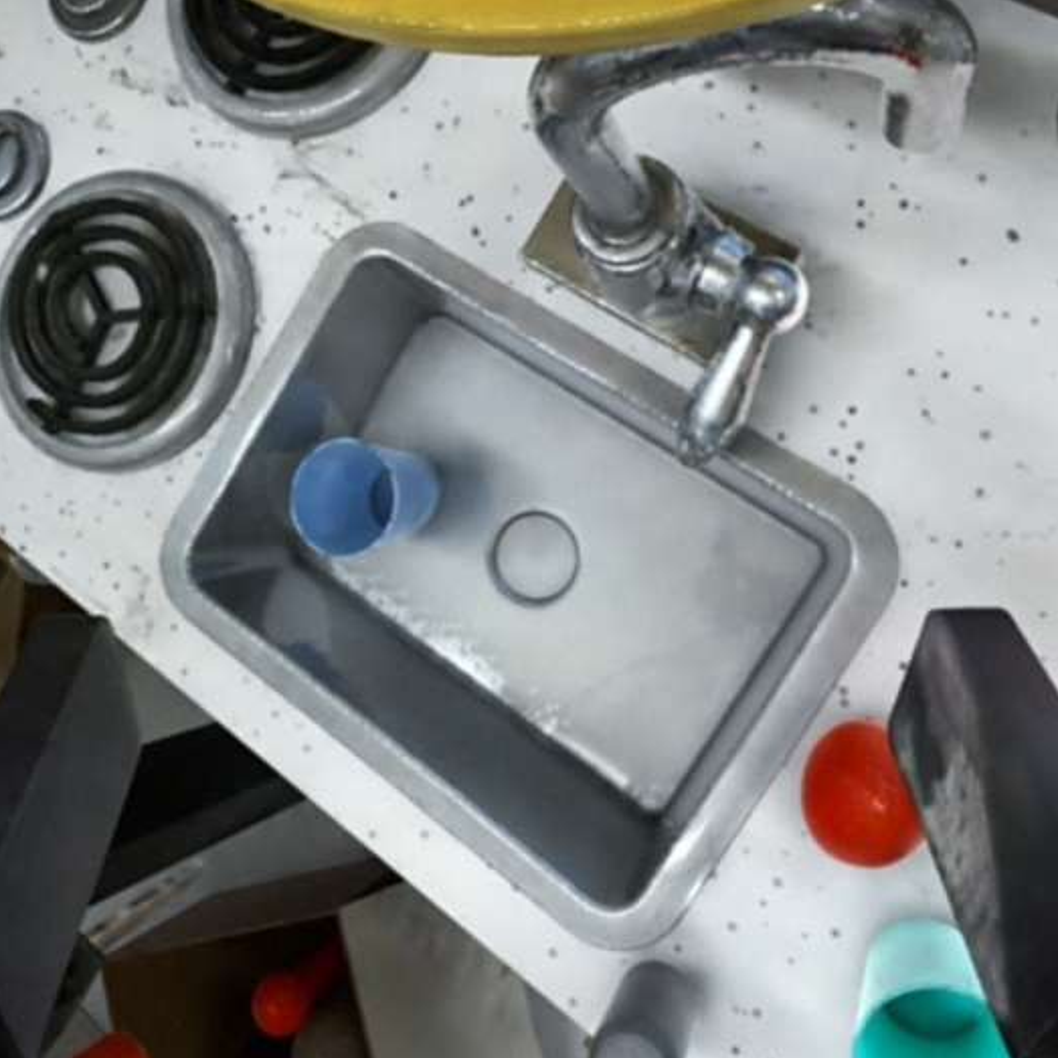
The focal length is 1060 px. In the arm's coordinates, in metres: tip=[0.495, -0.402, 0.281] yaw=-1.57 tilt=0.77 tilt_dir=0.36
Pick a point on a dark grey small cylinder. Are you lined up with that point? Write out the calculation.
Dark grey small cylinder: pixel (654, 1054)
Spot straight below the gripper: (742, 550)
Error right in the picture ~ -0.019 m
Error up in the picture ~ -0.147 m
Picture right, in the arm's axes = (cos(yaw), sin(yaw)) = (cos(-1.57), sin(-1.57)) = (0.001, -1.000)
Picture up, in the arm's axes = (-sin(yaw), cos(yaw)) = (1.000, 0.001)
Move = error right * picture right + error up * picture up = -0.019 * (0.001, -1.000) + (-0.147) * (1.000, 0.001) = (-0.147, 0.019) m
New position = tip + move = (0.495, -0.402) + (-0.147, 0.019) = (0.348, -0.383) m
Length of the move = sqrt((-0.147)**2 + 0.019**2) = 0.148 m
Lined up (within 0.02 m)? 0.148 >= 0.02, so no
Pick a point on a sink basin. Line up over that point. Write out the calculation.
Sink basin: pixel (634, 755)
Spot straight below the gripper: (742, 550)
Error right in the picture ~ -0.046 m
Error up in the picture ~ -0.086 m
Picture right, in the arm's axes = (cos(yaw), sin(yaw)) = (cos(-1.57), sin(-1.57)) = (0.001, -1.000)
Picture up, in the arm's axes = (-sin(yaw), cos(yaw)) = (1.000, 0.001)
Move = error right * picture right + error up * picture up = -0.046 * (0.001, -1.000) + (-0.086) * (1.000, 0.001) = (-0.086, 0.046) m
New position = tip + move = (0.495, -0.402) + (-0.086, 0.046) = (0.409, -0.356) m
Length of the move = sqrt((-0.086)**2 + 0.046**2) = 0.098 m
Already lined up (within 0.02 m)? 0.098 >= 0.02, so no
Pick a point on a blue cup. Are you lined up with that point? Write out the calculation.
Blue cup: pixel (355, 486)
Spot straight below the gripper: (742, 550)
Error right in the picture ~ -0.168 m
Error up in the picture ~ 0.027 m
Picture right, in the arm's axes = (cos(yaw), sin(yaw)) = (cos(-1.57), sin(-1.57)) = (0.001, -1.000)
Picture up, in the arm's axes = (-sin(yaw), cos(yaw)) = (1.000, 0.001)
Move = error right * picture right + error up * picture up = -0.168 * (0.001, -1.000) + 0.027 * (1.000, 0.001) = (0.027, 0.168) m
New position = tip + move = (0.495, -0.402) + (0.027, 0.168) = (0.522, -0.234) m
Length of the move = sqrt(0.027**2 + 0.168**2) = 0.170 m
Lined up (within 0.02 m)? 0.170 >= 0.02, so no
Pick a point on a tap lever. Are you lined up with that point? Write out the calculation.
Tap lever: pixel (757, 294)
Spot straight below the gripper: (742, 550)
Error right in the picture ~ 0.016 m
Error up in the picture ~ 0.081 m
Picture right, in the arm's axes = (cos(yaw), sin(yaw)) = (cos(-1.57), sin(-1.57)) = (0.001, -1.000)
Picture up, in the arm's axes = (-sin(yaw), cos(yaw)) = (1.000, 0.001)
Move = error right * picture right + error up * picture up = 0.016 * (0.001, -1.000) + 0.081 * (1.000, 0.001) = (0.081, -0.016) m
New position = tip + move = (0.495, -0.402) + (0.081, -0.016) = (0.576, -0.418) m
Length of the move = sqrt(0.081**2 + (-0.016)**2) = 0.083 m
Lined up (within 0.02 m)? 0.083 >= 0.02, so no
